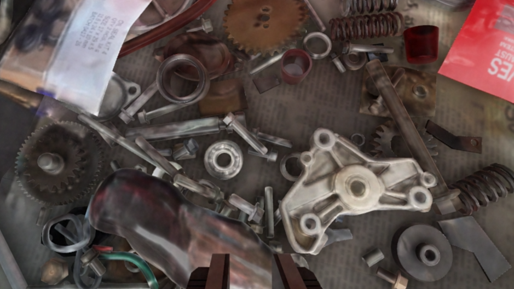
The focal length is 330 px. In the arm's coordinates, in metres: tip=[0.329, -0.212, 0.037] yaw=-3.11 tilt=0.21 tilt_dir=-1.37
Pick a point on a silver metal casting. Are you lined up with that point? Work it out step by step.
Silver metal casting: pixel (344, 185)
Where the gripper would land: (249, 252)
Offset right in the image ~ 0.060 m
Offset up in the image ~ 0.039 m
Image right, in the arm's axes = (cos(yaw), sin(yaw)) = (cos(-3.11), sin(-3.11)) = (-1.000, -0.032)
Image up, in the arm's axes = (-sin(yaw), cos(yaw)) = (0.032, -1.000)
Move = offset right * image right + offset up * image up = 0.060 * (-1.000, -0.032) + 0.039 * (0.032, -1.000) = (-0.059, -0.041) m
Target = tip + move = (0.329, -0.212) + (-0.059, -0.041) = (0.270, -0.253) m
Distance to move = sqrt((-0.059)**2 + (-0.041)**2) = 0.072 m
Lined up (within 0.02 m)? 0.072 >= 0.02, so no
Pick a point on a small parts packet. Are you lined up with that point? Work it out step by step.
Small parts packet: pixel (83, 9)
Where the gripper would land: (249, 252)
Offset right in the image ~ -0.129 m
Offset up in the image ~ 0.177 m
Image right, in the arm's axes = (cos(yaw), sin(yaw)) = (cos(-3.11), sin(-3.11)) = (-1.000, -0.032)
Image up, in the arm's axes = (-sin(yaw), cos(yaw)) = (0.032, -1.000)
Move = offset right * image right + offset up * image up = -0.129 * (-1.000, -0.032) + 0.177 * (0.032, -1.000) = (0.135, -0.173) m
Target = tip + move = (0.329, -0.212) + (0.135, -0.173) = (0.464, -0.385) m
Distance to move = sqrt(0.135**2 + (-0.173)**2) = 0.219 m
Lined up (within 0.02 m)? 0.219 >= 0.02, so no
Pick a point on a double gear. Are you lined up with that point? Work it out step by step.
Double gear: pixel (57, 159)
Where the gripper would land: (249, 252)
Offset right in the image ~ -0.132 m
Offset up in the image ~ 0.058 m
Image right, in the arm's axes = (cos(yaw), sin(yaw)) = (cos(-3.11), sin(-3.11)) = (-1.000, -0.032)
Image up, in the arm's axes = (-sin(yaw), cos(yaw)) = (0.032, -1.000)
Move = offset right * image right + offset up * image up = -0.132 * (-1.000, -0.032) + 0.058 * (0.032, -1.000) = (0.134, -0.054) m
Target = tip + move = (0.329, -0.212) + (0.134, -0.054) = (0.463, -0.266) m
Distance to move = sqrt(0.134**2 + (-0.054)**2) = 0.144 m
Lined up (within 0.02 m)? 0.144 >= 0.02, so no
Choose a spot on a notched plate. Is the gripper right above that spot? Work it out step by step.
Notched plate: pixel (489, 257)
Where the gripper would land: (249, 252)
Offset right in the image ~ 0.163 m
Offset up in the image ~ -0.008 m
Image right, in the arm's axes = (cos(yaw), sin(yaw)) = (cos(-3.11), sin(-3.11)) = (-1.000, -0.032)
Image up, in the arm's axes = (-sin(yaw), cos(yaw)) = (0.032, -1.000)
Move = offset right * image right + offset up * image up = 0.163 * (-1.000, -0.032) + (-0.008) * (0.032, -1.000) = (-0.163, 0.003) m
Target = tip + move = (0.329, -0.212) + (-0.163, 0.003) = (0.166, -0.209) m
Distance to move = sqrt((-0.163)**2 + 0.003**2) = 0.163 m
Lined up (within 0.02 m)? 0.163 >= 0.02, so no
